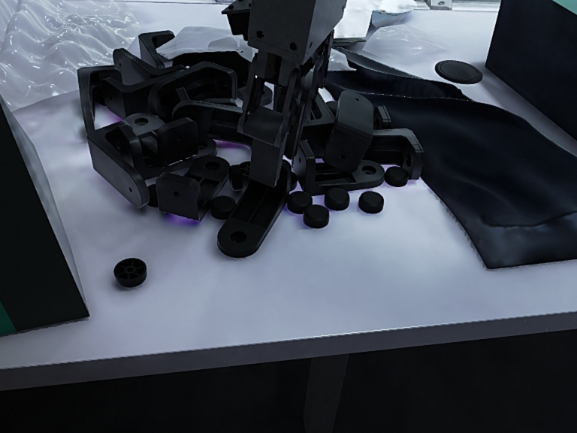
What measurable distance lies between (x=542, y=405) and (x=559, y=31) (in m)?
0.885

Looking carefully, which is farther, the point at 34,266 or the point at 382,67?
the point at 382,67

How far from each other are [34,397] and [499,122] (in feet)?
3.370

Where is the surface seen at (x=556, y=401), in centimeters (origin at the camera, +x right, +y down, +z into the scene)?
(58.4, 40.2, 120.1)

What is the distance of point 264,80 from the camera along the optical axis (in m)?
0.406

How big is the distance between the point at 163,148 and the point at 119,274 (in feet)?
0.407

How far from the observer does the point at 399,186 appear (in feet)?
1.737

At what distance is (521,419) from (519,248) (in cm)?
86.0

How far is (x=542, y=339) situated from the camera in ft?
4.341

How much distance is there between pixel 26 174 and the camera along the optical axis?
0.353m

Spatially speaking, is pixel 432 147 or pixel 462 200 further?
pixel 432 147

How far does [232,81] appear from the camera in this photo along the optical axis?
0.584m

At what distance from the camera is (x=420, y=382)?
48.11 inches

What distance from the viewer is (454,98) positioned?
63.4 centimetres

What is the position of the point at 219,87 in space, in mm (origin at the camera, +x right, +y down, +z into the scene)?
(-72, -135, 599)

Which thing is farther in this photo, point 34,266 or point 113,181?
point 113,181

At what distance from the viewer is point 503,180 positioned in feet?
1.749
